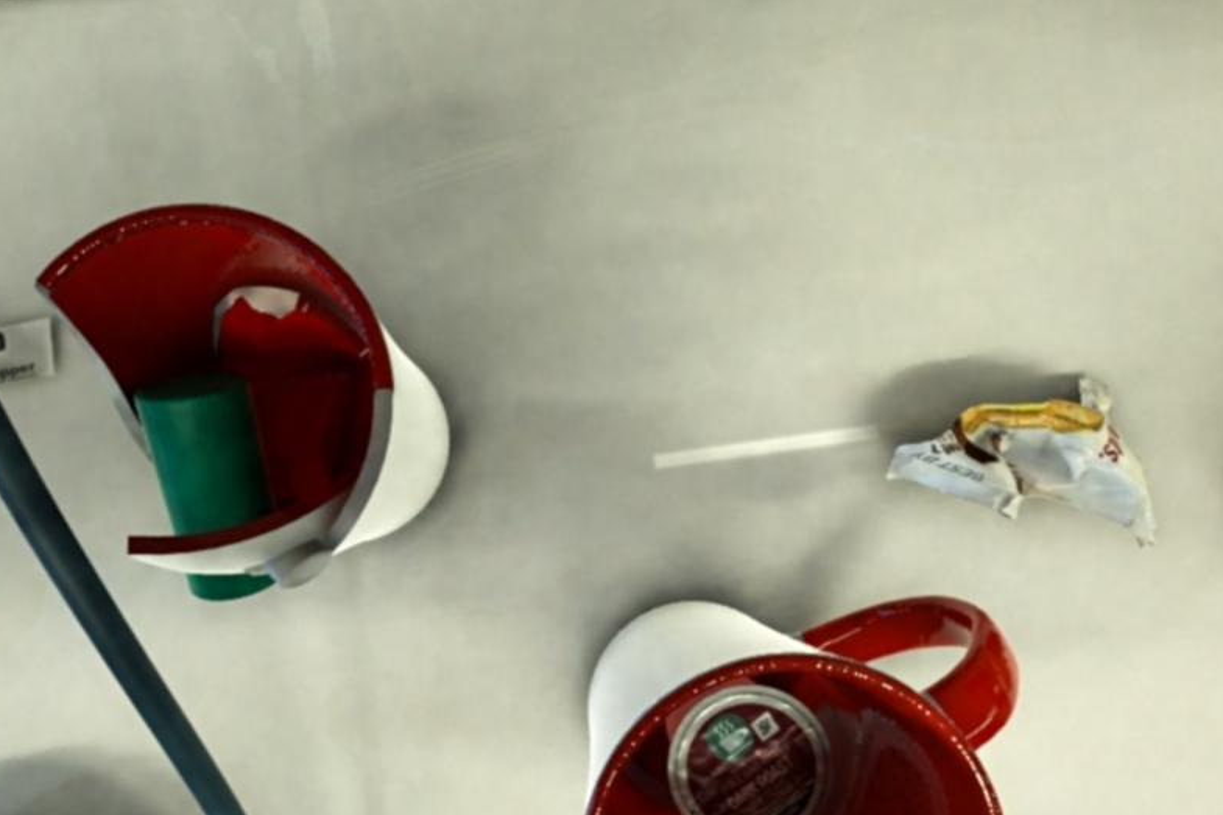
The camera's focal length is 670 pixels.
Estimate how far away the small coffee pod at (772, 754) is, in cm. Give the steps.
True span ≈ 5.0 cm
Endpoints: (676, 803), (824, 729)
Apparent span = √((824 - 676)² + (803 - 729)²) = 165 px
Distance from the camera = focal length × true span / apparent span = 670 × 5.0 / 165 = 20.3 cm
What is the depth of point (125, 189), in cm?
26.1
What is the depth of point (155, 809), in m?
0.252
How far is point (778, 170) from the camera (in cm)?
25.9
